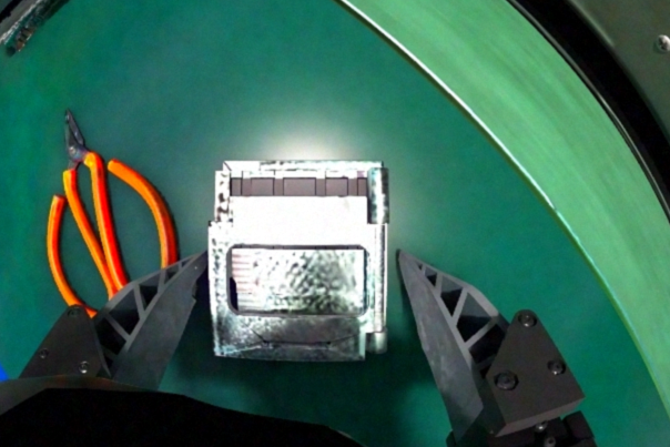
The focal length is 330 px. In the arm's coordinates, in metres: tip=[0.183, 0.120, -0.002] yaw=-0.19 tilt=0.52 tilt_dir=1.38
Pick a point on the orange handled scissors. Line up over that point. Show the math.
Orange handled scissors: at (74, 143)
Going straight down, the gripper lands at: (302, 255)
Gap right in the picture: about -0.130 m
Gap up in the picture: about 0.053 m
Picture right, in the arm's axes = (cos(yaw), sin(yaw)) = (cos(-0.19), sin(-0.19)) = (0.982, -0.189)
Picture up, in the arm's axes = (-sin(yaw), cos(yaw)) = (0.189, 0.982)
Move = gap right * picture right + gap up * picture up = -0.130 * (0.982, -0.189) + 0.053 * (0.189, 0.982) = (-0.118, 0.077) m
Target = tip + move = (0.183, 0.120) + (-0.118, 0.077) = (0.065, 0.197) m
Distance to move = sqrt((-0.118)^2 + 0.077^2) = 0.141 m
Lined up to begin with (within 0.02 m)? 0.141 >= 0.02, so no
